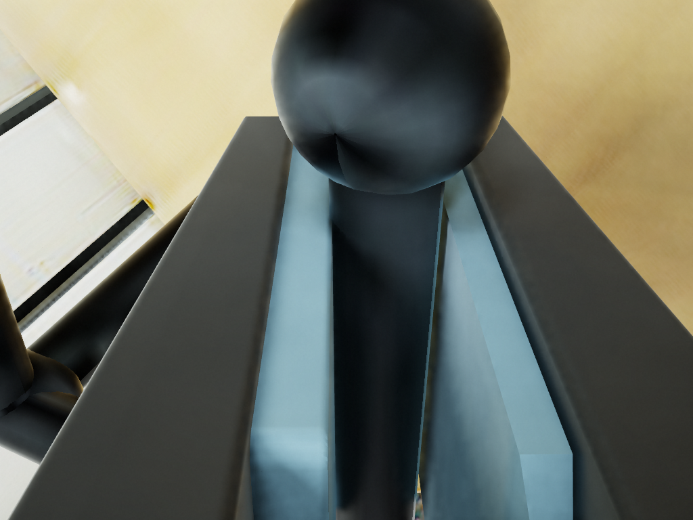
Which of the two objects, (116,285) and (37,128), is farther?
(37,128)

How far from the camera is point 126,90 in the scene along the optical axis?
39.5 centimetres

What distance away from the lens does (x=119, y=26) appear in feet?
1.22

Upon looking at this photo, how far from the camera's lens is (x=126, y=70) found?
1.268ft

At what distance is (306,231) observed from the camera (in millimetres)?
47

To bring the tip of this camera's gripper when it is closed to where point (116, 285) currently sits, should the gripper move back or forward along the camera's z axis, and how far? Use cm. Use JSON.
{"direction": "forward", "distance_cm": 3.0}

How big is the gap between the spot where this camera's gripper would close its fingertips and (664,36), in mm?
230

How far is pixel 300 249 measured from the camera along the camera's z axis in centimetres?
4.5

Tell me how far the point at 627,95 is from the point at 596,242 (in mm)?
258

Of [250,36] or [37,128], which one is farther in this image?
[37,128]

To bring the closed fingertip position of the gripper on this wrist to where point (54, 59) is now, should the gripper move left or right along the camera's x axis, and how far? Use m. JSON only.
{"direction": "left", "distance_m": 0.150}

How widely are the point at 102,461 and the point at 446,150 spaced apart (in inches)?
0.87

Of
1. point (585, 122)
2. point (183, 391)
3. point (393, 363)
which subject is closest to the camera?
point (183, 391)

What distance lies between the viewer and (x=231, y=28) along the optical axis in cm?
34.2

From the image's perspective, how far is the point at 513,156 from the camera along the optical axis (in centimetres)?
5.6

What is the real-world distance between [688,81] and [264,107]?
6.98 inches

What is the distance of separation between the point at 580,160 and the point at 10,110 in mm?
291

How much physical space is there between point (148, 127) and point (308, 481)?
393 mm

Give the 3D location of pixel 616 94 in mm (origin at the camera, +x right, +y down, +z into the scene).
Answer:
(94, -58, 282)

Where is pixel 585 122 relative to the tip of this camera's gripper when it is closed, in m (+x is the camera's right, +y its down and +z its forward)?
(0.085, -0.052, 0.223)

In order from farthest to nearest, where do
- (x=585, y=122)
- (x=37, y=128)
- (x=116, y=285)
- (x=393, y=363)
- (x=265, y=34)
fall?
(x=37, y=128)
(x=265, y=34)
(x=585, y=122)
(x=116, y=285)
(x=393, y=363)

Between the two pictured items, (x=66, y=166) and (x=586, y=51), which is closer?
(x=586, y=51)

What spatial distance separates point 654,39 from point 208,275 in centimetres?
26.0

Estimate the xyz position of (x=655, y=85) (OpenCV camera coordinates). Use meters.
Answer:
(0.105, -0.059, 0.274)

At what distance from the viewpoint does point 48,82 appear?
419 mm

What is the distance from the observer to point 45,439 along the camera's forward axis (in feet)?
0.27

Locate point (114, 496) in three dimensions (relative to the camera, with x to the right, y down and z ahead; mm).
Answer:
(-8, 8, 27)
